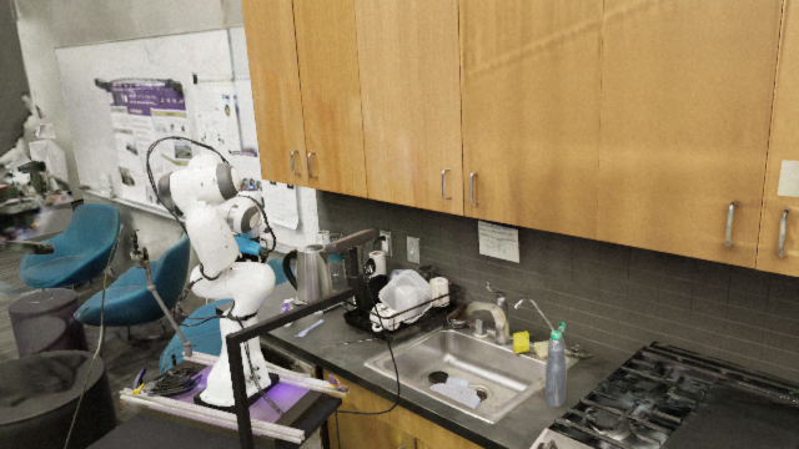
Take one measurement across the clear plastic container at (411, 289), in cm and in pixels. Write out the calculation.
Actual size ≈ 13.0 cm
Opposite edges: (393, 279), (416, 305)
Size in the image = √((416 − 393)² + (305 − 279)²) = 35 px
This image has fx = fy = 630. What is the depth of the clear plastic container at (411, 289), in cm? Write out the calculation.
Distance = focal length × actual size / size in the image = 630 × 13.0 / 35 = 234.0 cm
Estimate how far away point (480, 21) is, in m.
1.794
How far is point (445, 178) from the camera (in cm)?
202.8
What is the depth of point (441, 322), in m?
2.433
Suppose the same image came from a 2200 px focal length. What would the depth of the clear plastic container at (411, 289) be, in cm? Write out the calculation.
Distance = focal length × actual size / size in the image = 2200 × 13.0 / 35 = 817.1 cm
